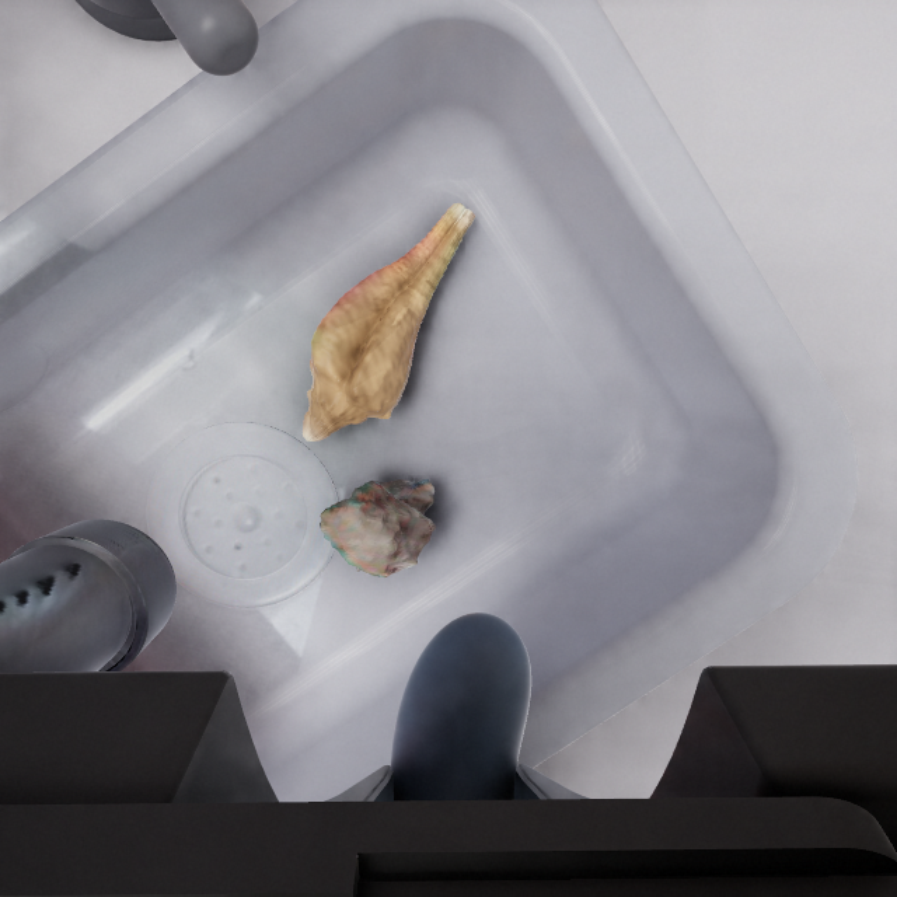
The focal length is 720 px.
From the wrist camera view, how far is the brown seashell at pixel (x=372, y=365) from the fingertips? about 0.110 m
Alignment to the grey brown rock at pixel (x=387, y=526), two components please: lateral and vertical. 0.018 m left; 0.017 m up
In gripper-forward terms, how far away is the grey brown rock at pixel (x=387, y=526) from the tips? about 0.075 m
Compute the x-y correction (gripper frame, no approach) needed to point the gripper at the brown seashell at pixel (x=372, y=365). 0.021 m left; 0.062 m up
